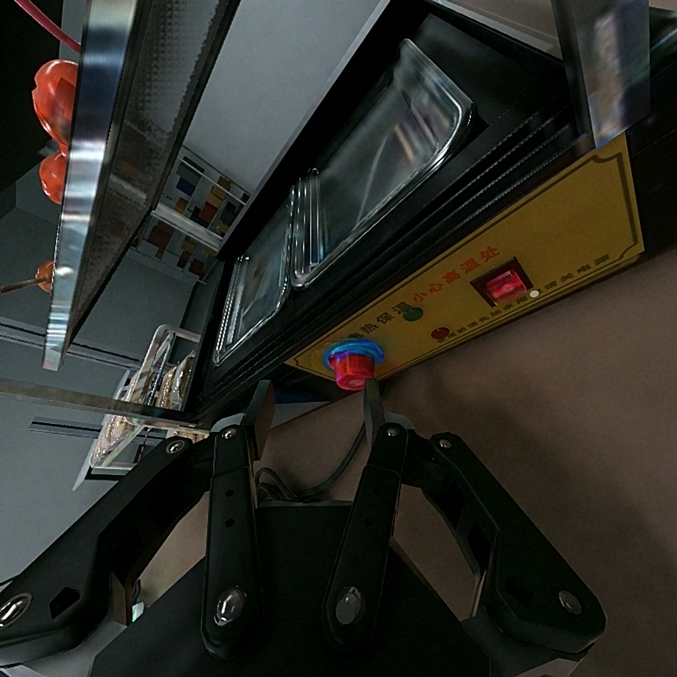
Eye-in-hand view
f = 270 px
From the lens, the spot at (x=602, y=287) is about 18.3 cm away.
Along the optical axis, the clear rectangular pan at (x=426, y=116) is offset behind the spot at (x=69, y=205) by 7.2 cm.
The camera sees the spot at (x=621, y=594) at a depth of 13.3 cm.
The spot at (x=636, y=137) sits 10.6 cm from the camera.
